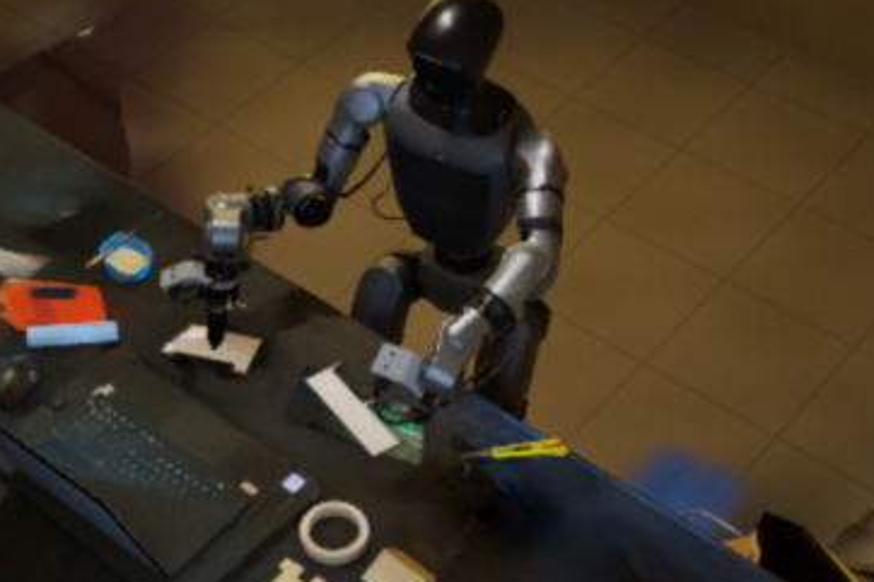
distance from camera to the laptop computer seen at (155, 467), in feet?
7.1 ft
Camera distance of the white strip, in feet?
7.2 ft
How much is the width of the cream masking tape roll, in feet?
0.3 ft
